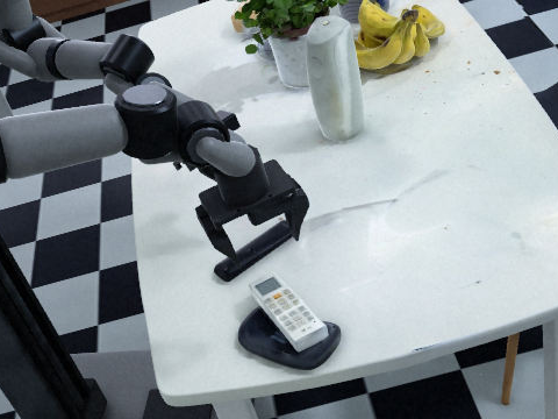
In terms of distance to the camera, between the white air freshener dispenser at (333,92) and the flat black slab at (280,350) the larger belongs to the white air freshener dispenser.
The distance between the camera and the white air conditioner remote at (305,325) comes out to 3 feet.
The black remote control at (276,236) has a depth from the camera of 4 feet.
The point at (476,400) appears at a camera distance of 6 feet.
Measured from the camera, the closer of the point at (278,304) and the point at (379,377) is the point at (278,304).
The point at (258,248) appears at a camera distance of 4 feet.
